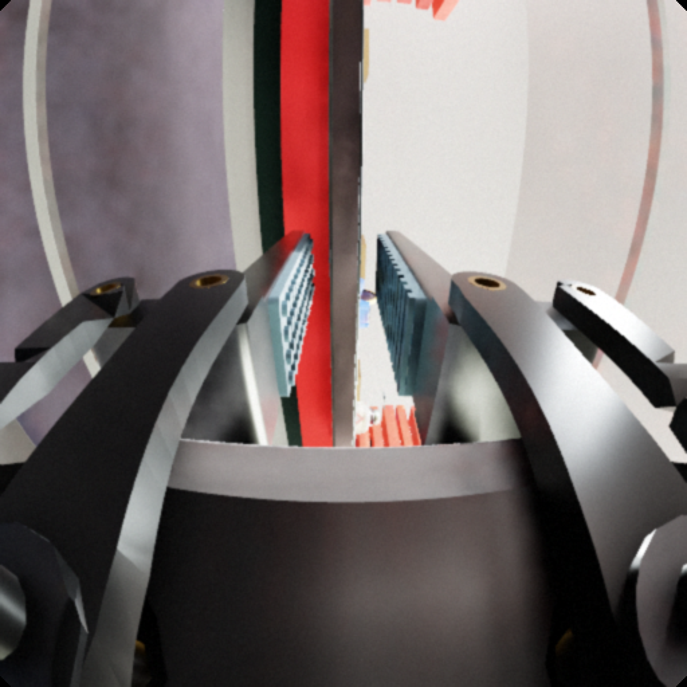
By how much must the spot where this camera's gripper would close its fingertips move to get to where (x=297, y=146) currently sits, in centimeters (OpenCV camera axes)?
(-1.9, -5.3, 0.6)

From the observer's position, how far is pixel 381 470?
24 mm

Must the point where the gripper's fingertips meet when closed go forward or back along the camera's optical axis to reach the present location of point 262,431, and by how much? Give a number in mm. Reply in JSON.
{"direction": "back", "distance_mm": 57}

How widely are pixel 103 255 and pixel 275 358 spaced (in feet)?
3.740

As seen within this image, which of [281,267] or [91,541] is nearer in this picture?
[91,541]

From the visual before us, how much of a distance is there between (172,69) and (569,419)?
5.839 ft

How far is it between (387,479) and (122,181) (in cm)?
130.4

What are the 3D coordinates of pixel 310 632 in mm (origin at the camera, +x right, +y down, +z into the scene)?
(-2, 15, 12)

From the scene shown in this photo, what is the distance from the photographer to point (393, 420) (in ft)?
2.618

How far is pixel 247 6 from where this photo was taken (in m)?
0.148

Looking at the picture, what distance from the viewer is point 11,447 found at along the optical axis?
1.511 feet

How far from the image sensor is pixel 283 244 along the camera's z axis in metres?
0.087

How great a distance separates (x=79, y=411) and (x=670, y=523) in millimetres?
41

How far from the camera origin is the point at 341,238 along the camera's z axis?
0.095 metres

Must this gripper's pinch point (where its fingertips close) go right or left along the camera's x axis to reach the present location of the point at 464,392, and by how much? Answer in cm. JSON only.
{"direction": "right", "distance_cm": 1.8}

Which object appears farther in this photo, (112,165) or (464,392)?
(112,165)

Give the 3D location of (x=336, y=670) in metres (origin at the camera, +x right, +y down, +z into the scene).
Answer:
(0.000, 0.016, 0.011)

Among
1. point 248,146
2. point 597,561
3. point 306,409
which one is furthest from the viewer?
point 248,146

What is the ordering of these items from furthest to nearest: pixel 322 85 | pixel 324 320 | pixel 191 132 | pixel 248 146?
pixel 191 132
pixel 248 146
pixel 324 320
pixel 322 85

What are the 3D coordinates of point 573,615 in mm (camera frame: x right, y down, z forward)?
(12, 15, 10)

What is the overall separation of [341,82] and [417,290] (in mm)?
64

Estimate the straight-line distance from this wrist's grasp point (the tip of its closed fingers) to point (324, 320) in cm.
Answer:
4.9

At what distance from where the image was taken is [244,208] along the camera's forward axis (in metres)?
0.244

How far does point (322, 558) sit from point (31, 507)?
0.061ft

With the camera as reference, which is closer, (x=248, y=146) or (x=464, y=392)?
(x=464, y=392)

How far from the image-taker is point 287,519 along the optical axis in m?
0.019

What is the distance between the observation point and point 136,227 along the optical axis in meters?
1.021
